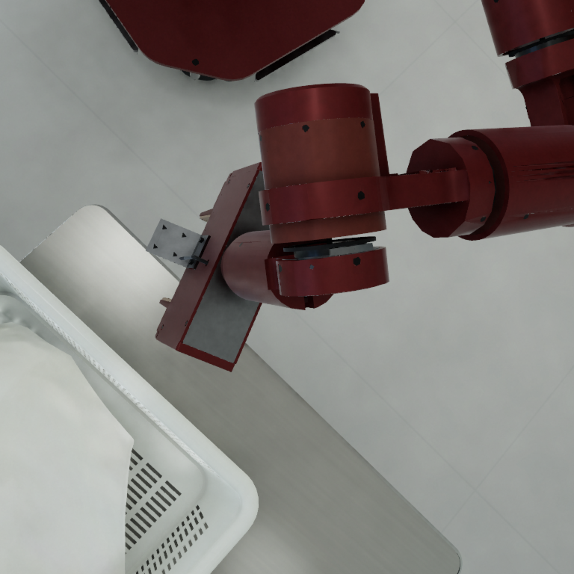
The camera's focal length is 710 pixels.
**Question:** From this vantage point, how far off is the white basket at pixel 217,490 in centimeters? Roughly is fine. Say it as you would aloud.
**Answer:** Seventy-seven centimetres.

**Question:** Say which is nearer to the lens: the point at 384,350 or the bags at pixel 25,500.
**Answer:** The bags at pixel 25,500.

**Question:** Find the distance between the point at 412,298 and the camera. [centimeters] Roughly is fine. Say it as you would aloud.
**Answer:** One hundred sixty-four centimetres.

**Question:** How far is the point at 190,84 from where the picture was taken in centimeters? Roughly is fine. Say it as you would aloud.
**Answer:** One hundred sixty centimetres.

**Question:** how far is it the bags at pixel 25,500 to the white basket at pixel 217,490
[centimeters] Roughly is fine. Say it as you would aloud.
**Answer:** Nineteen centimetres.

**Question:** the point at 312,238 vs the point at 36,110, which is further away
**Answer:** The point at 36,110.

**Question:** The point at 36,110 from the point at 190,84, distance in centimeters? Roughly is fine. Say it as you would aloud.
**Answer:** Thirty-three centimetres.

